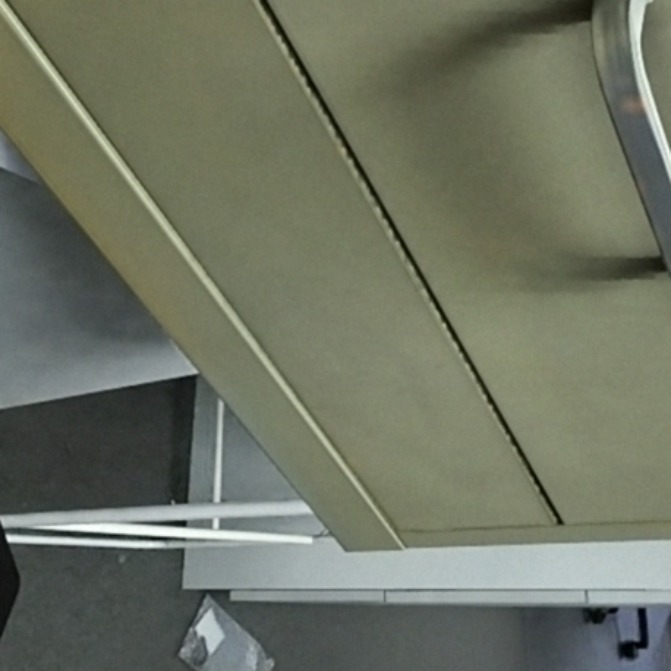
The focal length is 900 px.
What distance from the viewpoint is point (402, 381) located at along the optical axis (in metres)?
0.357

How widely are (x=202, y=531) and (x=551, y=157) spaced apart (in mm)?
978

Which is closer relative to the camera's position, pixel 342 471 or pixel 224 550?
pixel 342 471

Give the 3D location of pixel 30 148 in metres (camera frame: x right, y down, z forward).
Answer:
(-0.111, -0.068, 0.332)

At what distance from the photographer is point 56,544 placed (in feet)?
4.517

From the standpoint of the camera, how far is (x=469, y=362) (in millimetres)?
339

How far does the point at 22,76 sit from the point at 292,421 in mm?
176

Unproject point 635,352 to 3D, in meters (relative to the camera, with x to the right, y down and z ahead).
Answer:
(0.103, 0.006, 0.305)

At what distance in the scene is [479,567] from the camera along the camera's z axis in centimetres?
128.2

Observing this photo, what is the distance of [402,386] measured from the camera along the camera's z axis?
1.177ft

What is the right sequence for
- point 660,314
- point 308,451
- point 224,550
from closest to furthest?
point 660,314 → point 308,451 → point 224,550

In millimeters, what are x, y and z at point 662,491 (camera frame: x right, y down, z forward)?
(130, 62, 351)

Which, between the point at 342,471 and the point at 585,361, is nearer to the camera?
the point at 585,361

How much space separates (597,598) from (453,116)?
1.049 m

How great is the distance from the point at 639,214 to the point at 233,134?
5.19 inches

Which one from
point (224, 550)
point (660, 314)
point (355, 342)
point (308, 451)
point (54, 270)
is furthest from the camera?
point (224, 550)

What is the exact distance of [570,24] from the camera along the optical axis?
0.769ft

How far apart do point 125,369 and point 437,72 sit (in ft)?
1.897

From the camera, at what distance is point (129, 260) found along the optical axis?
1.171 feet

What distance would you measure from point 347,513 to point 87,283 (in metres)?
0.239

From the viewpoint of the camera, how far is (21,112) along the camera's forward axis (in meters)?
0.320

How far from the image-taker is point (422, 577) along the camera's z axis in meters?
1.330
